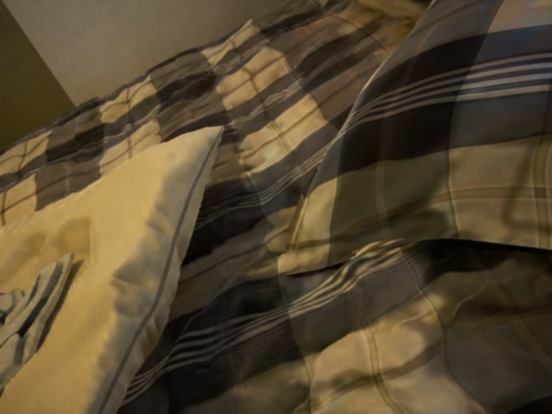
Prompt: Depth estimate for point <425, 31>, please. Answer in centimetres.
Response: 87.9 cm

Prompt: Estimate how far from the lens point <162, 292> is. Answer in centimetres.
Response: 70.5 cm

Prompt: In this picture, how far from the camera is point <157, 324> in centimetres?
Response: 69.9 cm

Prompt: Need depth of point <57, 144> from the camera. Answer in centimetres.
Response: 159.7 cm

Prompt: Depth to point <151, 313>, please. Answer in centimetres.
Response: 67.7 cm

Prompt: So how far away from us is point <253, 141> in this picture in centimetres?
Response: 120.2 cm

